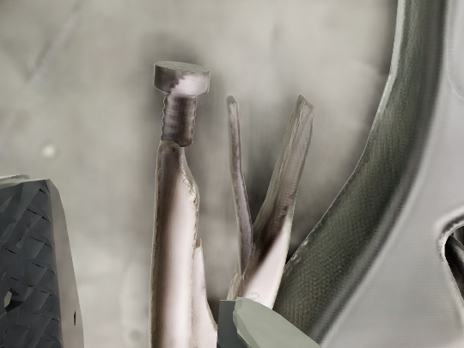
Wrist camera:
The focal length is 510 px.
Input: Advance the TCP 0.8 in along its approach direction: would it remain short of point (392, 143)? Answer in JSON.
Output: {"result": true}
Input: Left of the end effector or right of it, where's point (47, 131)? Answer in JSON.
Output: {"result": "left"}
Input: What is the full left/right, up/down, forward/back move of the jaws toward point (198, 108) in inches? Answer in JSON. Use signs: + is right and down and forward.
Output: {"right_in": 0.3, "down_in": -1.2, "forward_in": 2.1}
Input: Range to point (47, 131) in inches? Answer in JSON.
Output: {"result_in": 5.0}
